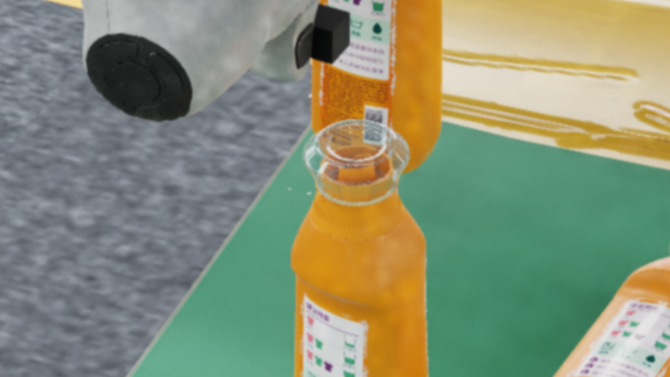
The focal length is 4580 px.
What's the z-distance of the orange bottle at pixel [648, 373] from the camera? 2.93m.
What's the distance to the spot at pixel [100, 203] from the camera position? 4.40m.
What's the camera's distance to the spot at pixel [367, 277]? 2.75m.
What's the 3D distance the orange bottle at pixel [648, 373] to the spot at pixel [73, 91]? 1.71m.
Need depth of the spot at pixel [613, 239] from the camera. 3.16m.
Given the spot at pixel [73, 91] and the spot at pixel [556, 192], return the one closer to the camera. The spot at pixel [556, 192].
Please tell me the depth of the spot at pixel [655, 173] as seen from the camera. 3.22m.
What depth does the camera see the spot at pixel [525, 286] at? 3.11m.
